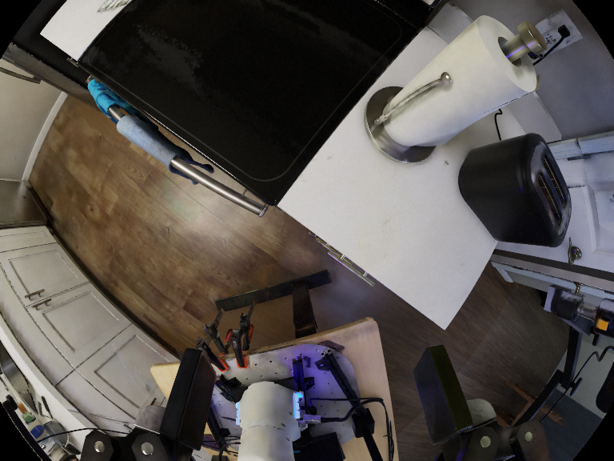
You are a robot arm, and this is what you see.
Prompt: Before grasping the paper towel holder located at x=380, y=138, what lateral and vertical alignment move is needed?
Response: Right 13.4 centimetres; up 3.9 centimetres.

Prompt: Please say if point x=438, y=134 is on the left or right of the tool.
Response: Right.

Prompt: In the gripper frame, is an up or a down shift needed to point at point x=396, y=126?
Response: Up.

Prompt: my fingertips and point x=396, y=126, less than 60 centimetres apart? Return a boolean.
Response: True

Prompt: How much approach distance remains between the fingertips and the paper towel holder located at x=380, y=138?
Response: 39.1 centimetres.

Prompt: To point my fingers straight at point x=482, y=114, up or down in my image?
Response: Up.

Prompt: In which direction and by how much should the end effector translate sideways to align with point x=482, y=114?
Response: Right 23.3 centimetres.

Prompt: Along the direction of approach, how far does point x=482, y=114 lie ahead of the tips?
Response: 22.6 centimetres.

